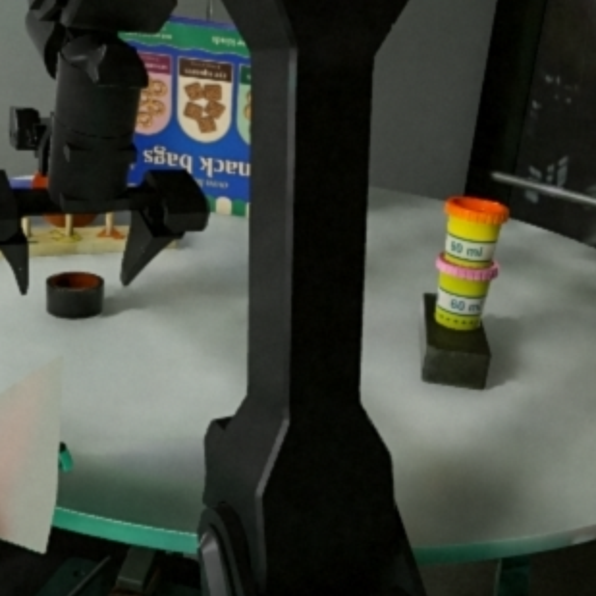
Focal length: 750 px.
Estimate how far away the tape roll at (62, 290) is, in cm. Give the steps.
Physical size ≈ 4.4 cm
Edges: (46, 296), (103, 296)
Apparent size = 103 − 46 = 57 px
Depth = focal length × physical size ÷ apparent size = 750 × 4.4 ÷ 57 = 57.9 cm
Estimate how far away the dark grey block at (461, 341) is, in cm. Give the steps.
Physical size ≈ 5.5 cm
Edges: (419, 341), (487, 341)
Apparent size = 487 − 419 = 68 px
Depth = focal length × physical size ÷ apparent size = 750 × 5.5 ÷ 68 = 60.7 cm
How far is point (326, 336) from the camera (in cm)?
30.9
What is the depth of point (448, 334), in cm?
60.1
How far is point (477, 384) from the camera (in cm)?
58.1
